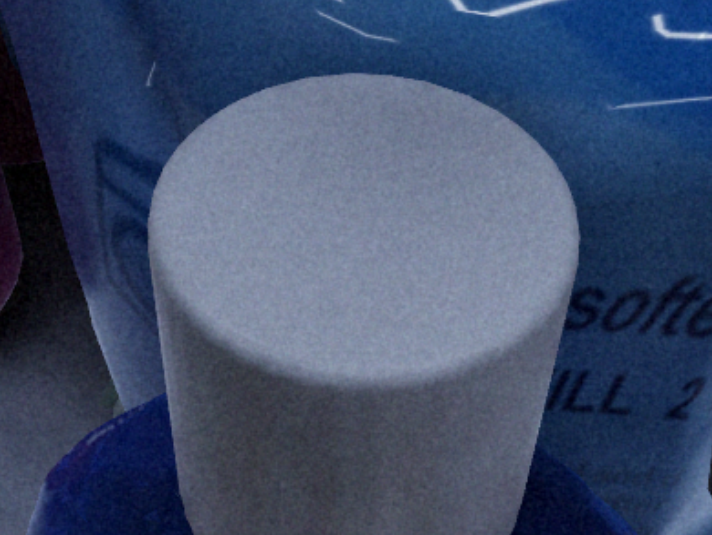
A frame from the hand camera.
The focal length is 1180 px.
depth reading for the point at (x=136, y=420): 11.5 centimeters.
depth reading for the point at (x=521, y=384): 7.9 centimeters.
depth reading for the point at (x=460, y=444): 7.9 centimeters.
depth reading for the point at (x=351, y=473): 7.9 centimeters.
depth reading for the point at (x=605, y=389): 14.5 centimeters.
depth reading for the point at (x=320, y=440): 7.6 centimeters.
